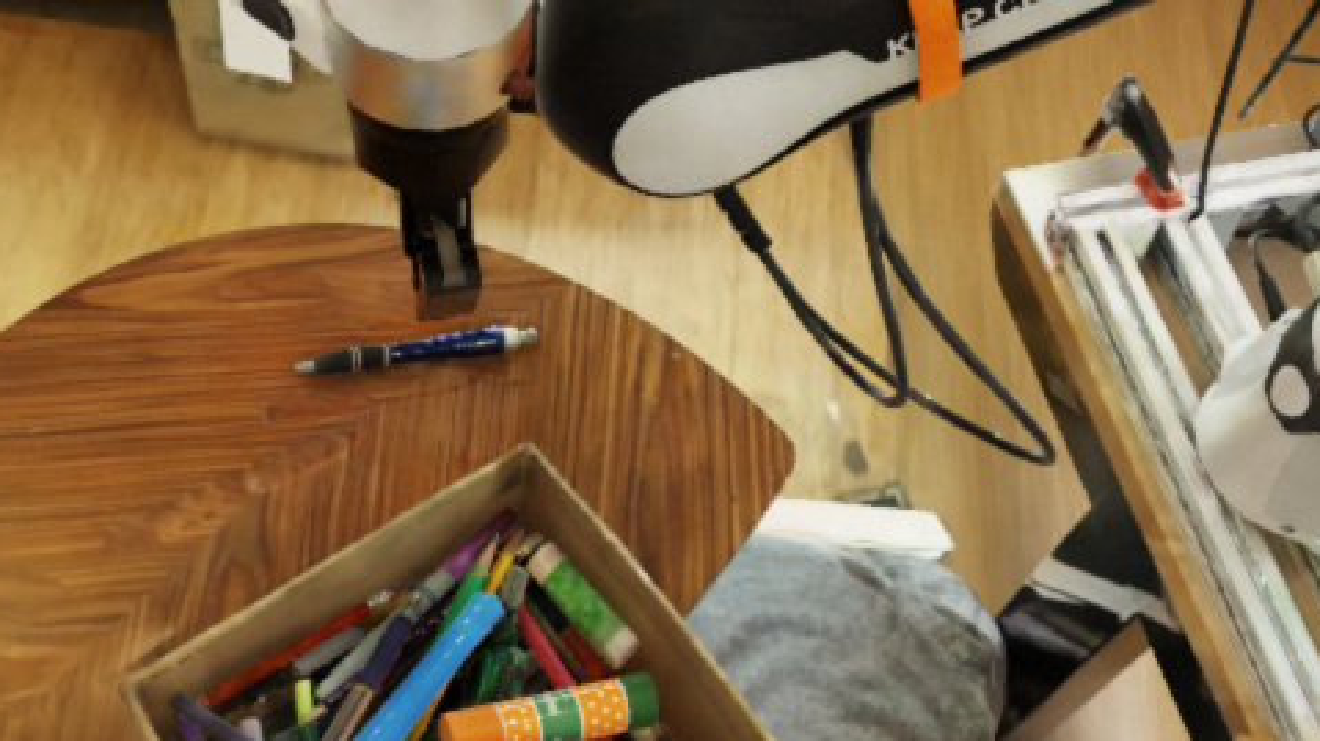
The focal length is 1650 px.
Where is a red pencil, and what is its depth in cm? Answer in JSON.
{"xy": [287, 656], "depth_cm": 80.7}
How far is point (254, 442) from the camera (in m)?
0.922
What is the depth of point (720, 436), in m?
0.955
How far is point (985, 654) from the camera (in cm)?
147.3
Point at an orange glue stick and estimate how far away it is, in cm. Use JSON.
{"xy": [522, 720], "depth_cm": 77.4}
